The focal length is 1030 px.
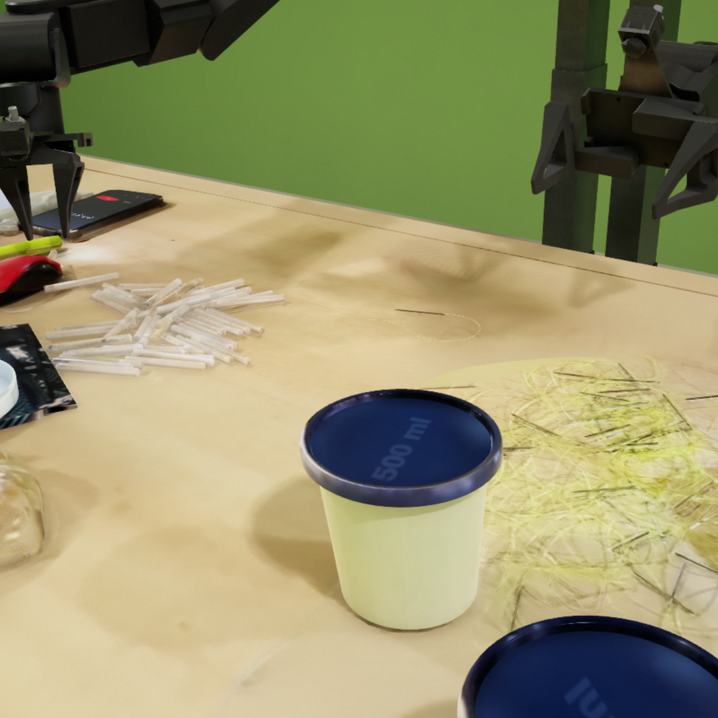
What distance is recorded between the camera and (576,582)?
0.576 m

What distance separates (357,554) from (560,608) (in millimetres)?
120

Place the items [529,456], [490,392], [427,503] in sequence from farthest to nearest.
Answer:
[490,392] → [529,456] → [427,503]

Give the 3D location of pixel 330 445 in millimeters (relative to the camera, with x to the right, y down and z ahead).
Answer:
(-15, 45, 529)

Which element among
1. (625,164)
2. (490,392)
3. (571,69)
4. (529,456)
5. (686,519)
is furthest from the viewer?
(571,69)

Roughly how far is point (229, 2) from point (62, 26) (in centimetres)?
20.8

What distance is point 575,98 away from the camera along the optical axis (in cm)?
133.8

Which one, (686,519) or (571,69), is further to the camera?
(571,69)

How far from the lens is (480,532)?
1.779 ft

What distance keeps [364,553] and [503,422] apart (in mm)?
249

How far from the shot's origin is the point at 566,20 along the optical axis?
4.292 feet

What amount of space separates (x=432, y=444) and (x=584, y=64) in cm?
92.9

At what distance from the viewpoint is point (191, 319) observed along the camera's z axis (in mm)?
912

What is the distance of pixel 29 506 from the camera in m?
0.629

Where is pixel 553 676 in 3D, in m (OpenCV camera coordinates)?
(0.070, 0.115, 0.372)

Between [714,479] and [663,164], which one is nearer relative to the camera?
[714,479]

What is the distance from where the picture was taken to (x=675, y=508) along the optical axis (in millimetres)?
633

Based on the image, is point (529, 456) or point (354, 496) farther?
point (529, 456)

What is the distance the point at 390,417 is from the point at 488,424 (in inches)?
2.08

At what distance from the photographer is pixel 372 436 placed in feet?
1.760

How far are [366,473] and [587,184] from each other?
39.58 inches

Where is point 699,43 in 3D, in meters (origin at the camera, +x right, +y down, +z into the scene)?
(0.306, -0.284, 0.923)

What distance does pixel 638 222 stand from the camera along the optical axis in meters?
1.350
